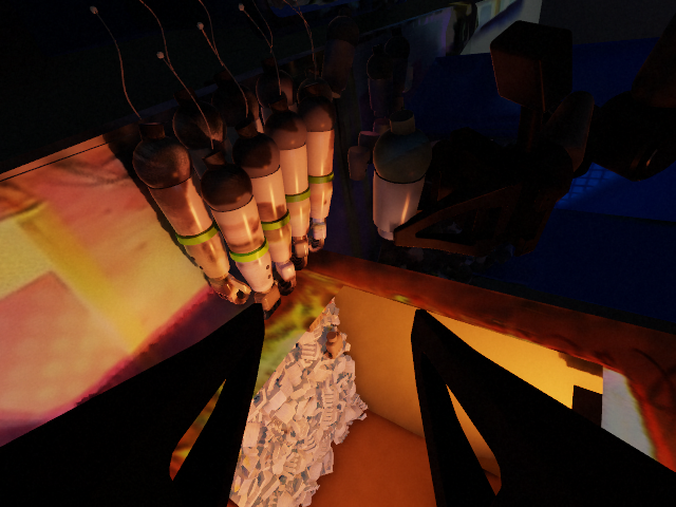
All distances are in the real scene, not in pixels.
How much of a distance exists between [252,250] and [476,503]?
0.22 m

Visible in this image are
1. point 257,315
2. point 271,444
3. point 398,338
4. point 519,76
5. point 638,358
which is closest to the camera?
point 257,315

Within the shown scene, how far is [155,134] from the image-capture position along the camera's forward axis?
21.0 cm

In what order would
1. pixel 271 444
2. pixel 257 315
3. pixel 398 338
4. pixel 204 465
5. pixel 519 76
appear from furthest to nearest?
pixel 398 338
pixel 271 444
pixel 519 76
pixel 257 315
pixel 204 465

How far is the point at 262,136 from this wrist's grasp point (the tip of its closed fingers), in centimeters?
17.9

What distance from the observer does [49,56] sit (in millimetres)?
703

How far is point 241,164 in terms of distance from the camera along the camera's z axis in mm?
244

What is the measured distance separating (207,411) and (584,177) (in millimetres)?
838

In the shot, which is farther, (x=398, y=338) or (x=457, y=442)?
(x=398, y=338)

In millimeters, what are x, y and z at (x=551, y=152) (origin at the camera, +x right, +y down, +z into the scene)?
(160, -76, 243)

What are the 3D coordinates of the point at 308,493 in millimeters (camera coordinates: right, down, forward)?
(-45, 374, 504)

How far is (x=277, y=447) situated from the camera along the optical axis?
1.246ft

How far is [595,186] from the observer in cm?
71.4

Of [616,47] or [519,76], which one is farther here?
[616,47]

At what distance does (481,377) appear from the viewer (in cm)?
6.9

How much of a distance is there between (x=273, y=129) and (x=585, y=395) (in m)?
0.36

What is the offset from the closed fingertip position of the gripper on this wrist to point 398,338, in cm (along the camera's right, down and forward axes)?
(8.1, 9.0, 31.5)

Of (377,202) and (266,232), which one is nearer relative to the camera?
(377,202)

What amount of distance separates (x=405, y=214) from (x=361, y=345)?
0.32 meters

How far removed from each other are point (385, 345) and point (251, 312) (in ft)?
1.27

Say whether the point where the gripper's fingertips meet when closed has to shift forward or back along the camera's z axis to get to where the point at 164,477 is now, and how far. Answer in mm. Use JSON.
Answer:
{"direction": "back", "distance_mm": 61}

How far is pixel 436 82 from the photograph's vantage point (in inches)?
23.56

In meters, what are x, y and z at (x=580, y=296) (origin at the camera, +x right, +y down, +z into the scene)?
(0.517, 0.091, 0.691)

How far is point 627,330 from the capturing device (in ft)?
0.85

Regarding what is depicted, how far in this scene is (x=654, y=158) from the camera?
0.27 meters

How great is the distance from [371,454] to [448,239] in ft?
1.57

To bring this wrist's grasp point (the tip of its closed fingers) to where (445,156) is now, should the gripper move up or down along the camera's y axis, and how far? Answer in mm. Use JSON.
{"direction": "up", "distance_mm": 97}
